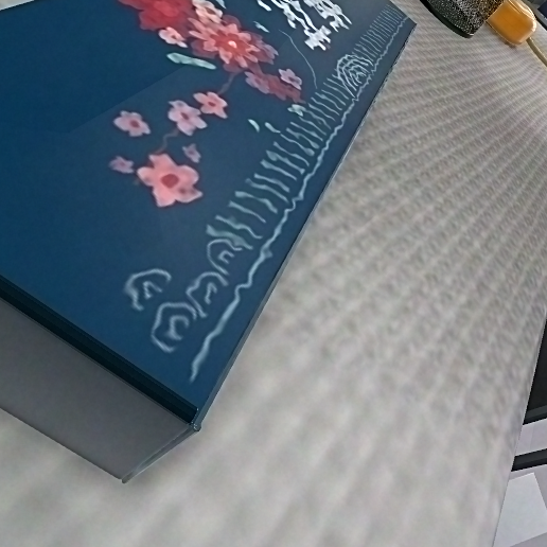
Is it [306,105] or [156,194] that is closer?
[156,194]

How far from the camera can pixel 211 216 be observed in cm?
6.2

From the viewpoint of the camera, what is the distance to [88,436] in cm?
6.8

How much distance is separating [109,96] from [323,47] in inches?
2.52

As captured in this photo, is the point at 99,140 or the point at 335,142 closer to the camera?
the point at 99,140

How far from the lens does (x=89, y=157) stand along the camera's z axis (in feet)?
0.187

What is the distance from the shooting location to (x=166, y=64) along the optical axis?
0.072 m

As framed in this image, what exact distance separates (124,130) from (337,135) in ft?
0.147

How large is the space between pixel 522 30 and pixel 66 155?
0.509 metres

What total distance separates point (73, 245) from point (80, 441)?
1.30 inches

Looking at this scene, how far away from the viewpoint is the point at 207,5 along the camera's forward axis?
85 millimetres

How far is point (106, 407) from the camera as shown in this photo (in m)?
0.056

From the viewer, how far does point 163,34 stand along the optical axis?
0.075 metres

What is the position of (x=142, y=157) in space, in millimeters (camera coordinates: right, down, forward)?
(-18, -17, 61)

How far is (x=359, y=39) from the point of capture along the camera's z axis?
0.381ft

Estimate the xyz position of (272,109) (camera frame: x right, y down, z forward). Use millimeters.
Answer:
(0, -33, 81)
